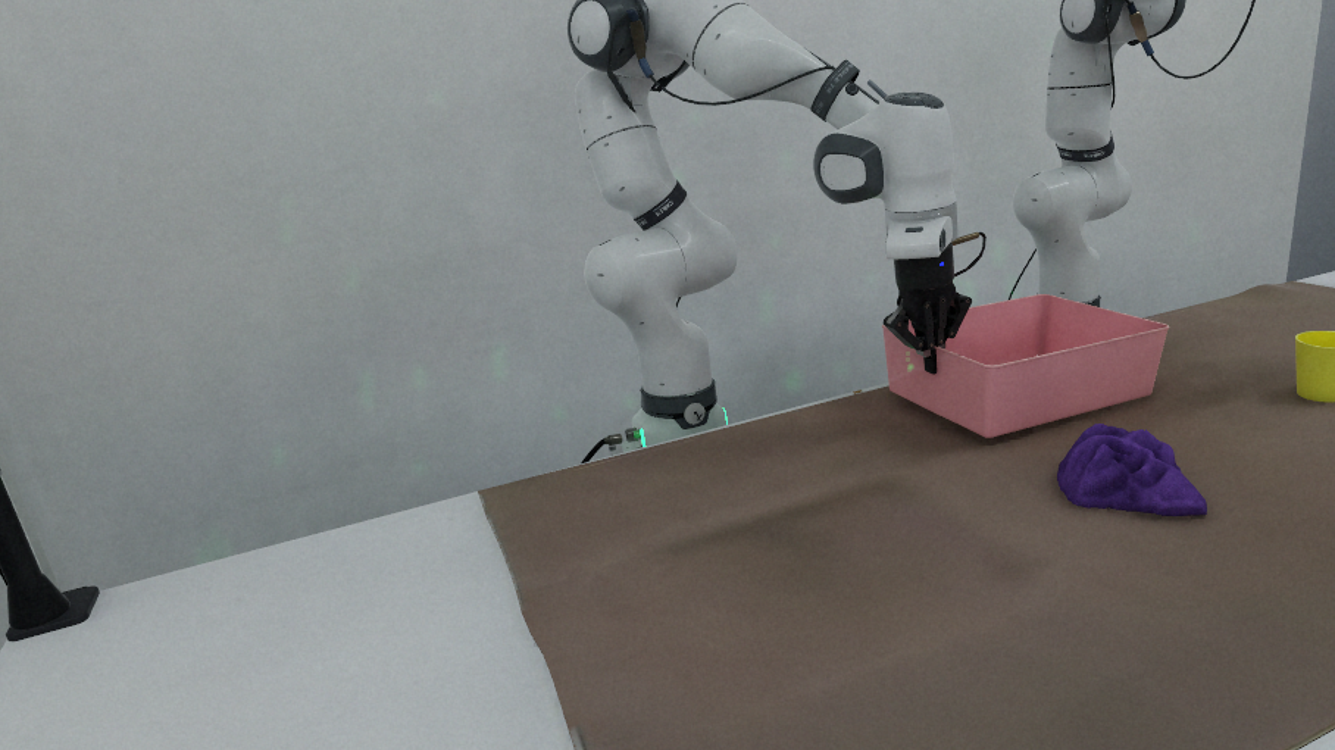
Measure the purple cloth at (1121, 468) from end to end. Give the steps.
Physical size ≈ 13.7 cm
Edge pixels: (1060, 462), (1183, 475)
Apparent size = √((1183 - 1060)² + (475 - 462)²) = 124 px
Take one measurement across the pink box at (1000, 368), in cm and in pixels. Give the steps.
Physical size ≈ 37.9 cm
Edge pixels: (889, 390), (1165, 336)
Apparent size = √((1165 - 889)² + (390 - 336)²) = 281 px
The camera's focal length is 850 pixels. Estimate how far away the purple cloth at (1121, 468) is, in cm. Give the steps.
Distance from the camera = focal length × physical size / apparent size = 850 × 13.7 / 124 = 93.9 cm
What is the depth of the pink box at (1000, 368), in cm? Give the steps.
Distance from the camera = focal length × physical size / apparent size = 850 × 37.9 / 281 = 114.6 cm
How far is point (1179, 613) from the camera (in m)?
0.746
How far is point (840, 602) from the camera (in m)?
0.807
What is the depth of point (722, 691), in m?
0.703
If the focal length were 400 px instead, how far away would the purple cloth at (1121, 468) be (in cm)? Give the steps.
Distance from the camera = focal length × physical size / apparent size = 400 × 13.7 / 124 = 44.2 cm
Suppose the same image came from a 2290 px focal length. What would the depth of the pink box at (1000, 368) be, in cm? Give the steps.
Distance from the camera = focal length × physical size / apparent size = 2290 × 37.9 / 281 = 308.9 cm
